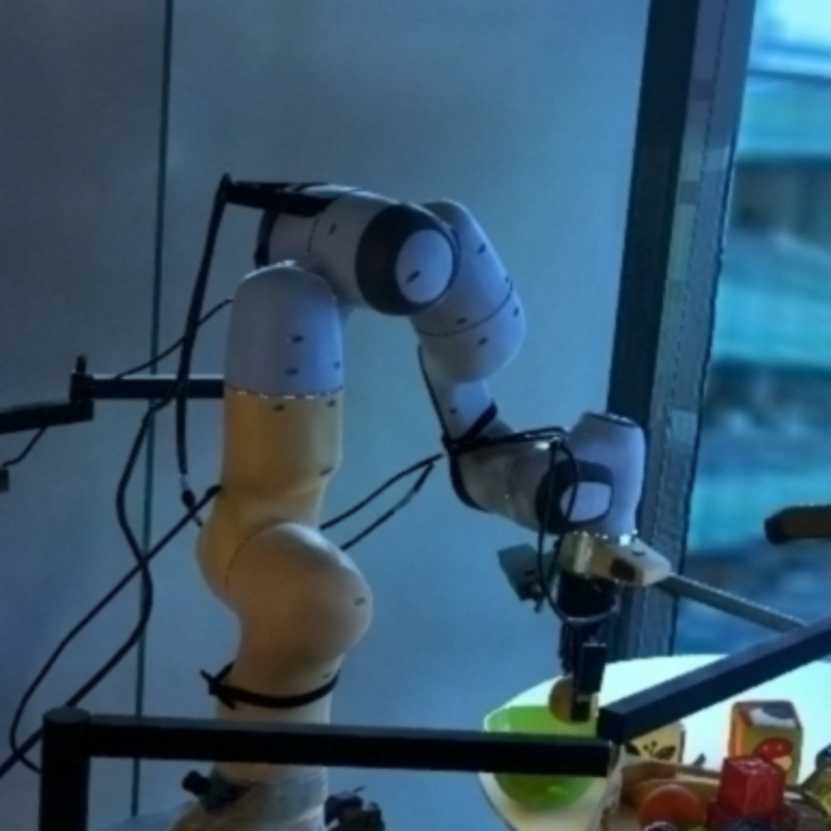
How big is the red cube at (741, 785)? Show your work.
True span ~ 7.3 cm
Endpoints: (719, 782), (783, 791)
Apparent span = sqrt((783 - 719)**2 + (791 - 782)**2) = 65 px
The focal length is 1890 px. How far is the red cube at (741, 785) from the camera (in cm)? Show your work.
Distance = focal length * true span / apparent span = 1890 * 7.3 / 65 = 212.3 cm
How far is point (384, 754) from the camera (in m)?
1.381
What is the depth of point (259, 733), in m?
1.360
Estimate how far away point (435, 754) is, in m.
1.388
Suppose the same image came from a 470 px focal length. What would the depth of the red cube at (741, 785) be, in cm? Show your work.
Distance = focal length * true span / apparent span = 470 * 7.3 / 65 = 52.8 cm
